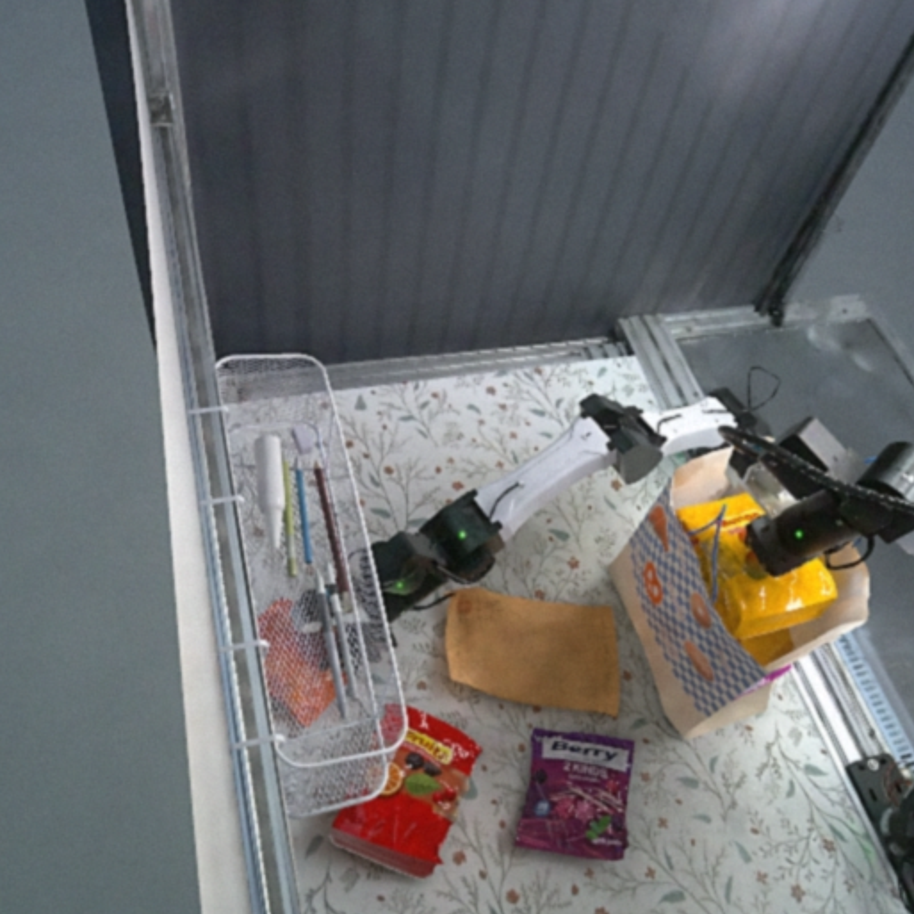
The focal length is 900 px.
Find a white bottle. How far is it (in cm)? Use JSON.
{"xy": [266, 469], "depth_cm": 87.9}
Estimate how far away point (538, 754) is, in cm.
113.1
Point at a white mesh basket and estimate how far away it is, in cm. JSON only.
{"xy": [373, 754], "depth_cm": 65.6}
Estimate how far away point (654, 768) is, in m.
1.16
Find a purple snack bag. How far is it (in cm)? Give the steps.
Position in the image: (563, 779)
Opposite edges: (569, 854), (589, 734)
Apparent size = sqrt((589 - 569)^2 + (854 - 734)^2) = 122 px
Physical size: about 15.1 cm
Depth = focal length * physical size / apparent size = 900 * 15.1 / 122 = 111.4 cm
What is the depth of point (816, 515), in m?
0.92
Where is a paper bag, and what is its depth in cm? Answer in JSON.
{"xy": [677, 615], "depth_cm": 108.5}
